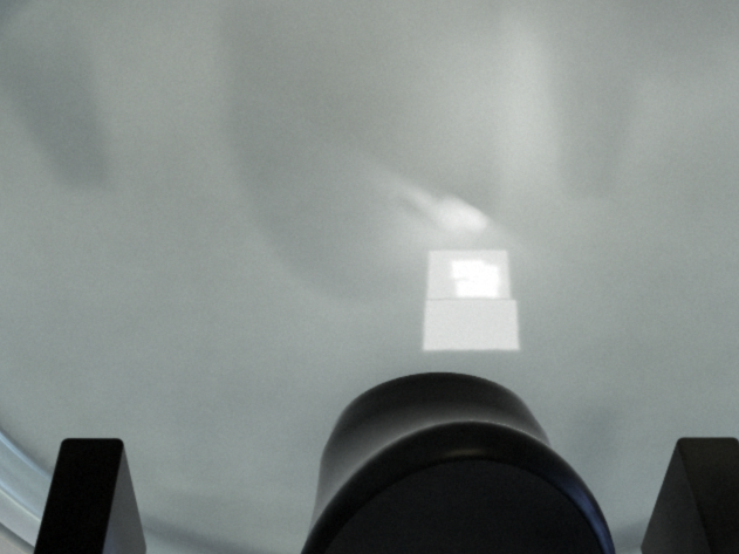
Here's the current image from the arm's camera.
The distance from the camera to the spot at pixel 738,462 comes out to 0.11 metres.
The spot at pixel 95,453 sits 0.11 metres from the camera.
The spot at pixel 713,492 and the spot at pixel 590,503 sit about 0.02 metres from each other.
Straight-line distance, the spot at pixel 95,453 to the spot at pixel 471,549: 0.04 metres.
The z-distance from the camera to the spot at pixel 590,503 is 0.10 metres.
Looking through the camera, the spot at pixel 52,529 is about 0.10 metres away.
